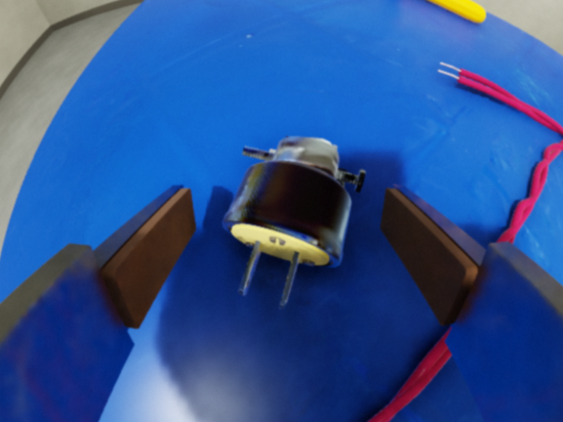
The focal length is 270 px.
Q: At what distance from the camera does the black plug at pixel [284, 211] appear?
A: Approx. 2.6 in
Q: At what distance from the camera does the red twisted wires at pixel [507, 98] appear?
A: Approx. 4.8 in
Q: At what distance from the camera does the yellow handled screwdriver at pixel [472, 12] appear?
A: Approx. 6.4 in
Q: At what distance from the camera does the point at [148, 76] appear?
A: Approx. 5.4 in
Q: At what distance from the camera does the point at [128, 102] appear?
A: Approx. 5.1 in
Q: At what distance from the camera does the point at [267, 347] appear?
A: Approx. 3.4 in
